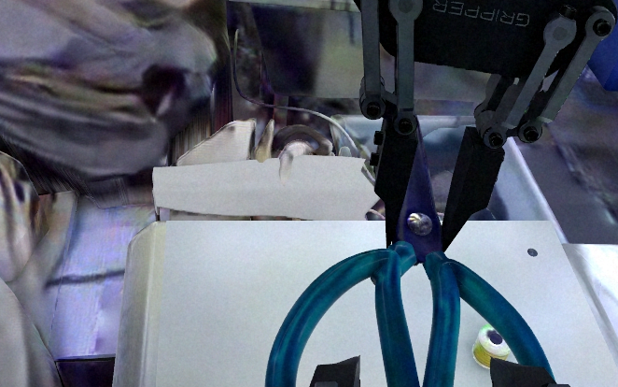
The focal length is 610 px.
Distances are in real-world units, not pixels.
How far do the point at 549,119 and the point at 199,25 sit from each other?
0.984 meters

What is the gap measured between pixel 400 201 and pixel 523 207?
3.242ft

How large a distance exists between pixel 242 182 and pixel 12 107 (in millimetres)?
392

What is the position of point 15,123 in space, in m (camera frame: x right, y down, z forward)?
(-0.449, -0.107, 1.037)

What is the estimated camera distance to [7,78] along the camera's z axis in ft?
3.409

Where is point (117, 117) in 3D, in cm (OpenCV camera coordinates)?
(-29.4, -11.8, 101.8)

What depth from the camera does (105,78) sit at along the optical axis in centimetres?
102.1

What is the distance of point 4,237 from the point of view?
0.910 m

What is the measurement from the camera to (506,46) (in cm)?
20.3

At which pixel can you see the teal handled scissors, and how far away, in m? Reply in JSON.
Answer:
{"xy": [385, 270], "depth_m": 0.243}

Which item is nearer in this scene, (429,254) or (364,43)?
(364,43)

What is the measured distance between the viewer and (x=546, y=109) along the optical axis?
0.680ft

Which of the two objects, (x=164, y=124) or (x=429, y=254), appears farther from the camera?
(x=164, y=124)

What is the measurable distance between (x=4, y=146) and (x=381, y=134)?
1.015m

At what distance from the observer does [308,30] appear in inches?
47.86

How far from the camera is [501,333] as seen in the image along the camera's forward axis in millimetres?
235

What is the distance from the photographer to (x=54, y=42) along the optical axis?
103.8cm

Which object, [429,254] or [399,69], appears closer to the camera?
[399,69]
